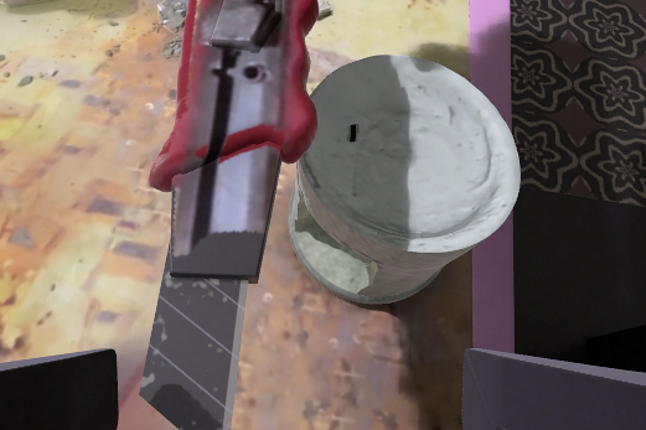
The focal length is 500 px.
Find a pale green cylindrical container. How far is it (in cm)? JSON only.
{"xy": [411, 201], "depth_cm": 17.7}
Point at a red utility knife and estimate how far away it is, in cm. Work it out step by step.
Position in the image: (222, 238)
Edge pixels: (168, 137), (295, 163)
Size in pixels = sqrt((295 - 168)**2 + (163 - 137)**2) = 130 px
True size ~ 3.0 cm
Depth = focal length * true size / size in pixels = 500 * 3.0 / 130 = 11.5 cm
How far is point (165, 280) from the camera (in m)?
0.105
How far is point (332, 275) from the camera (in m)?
0.224
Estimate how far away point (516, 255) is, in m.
0.768
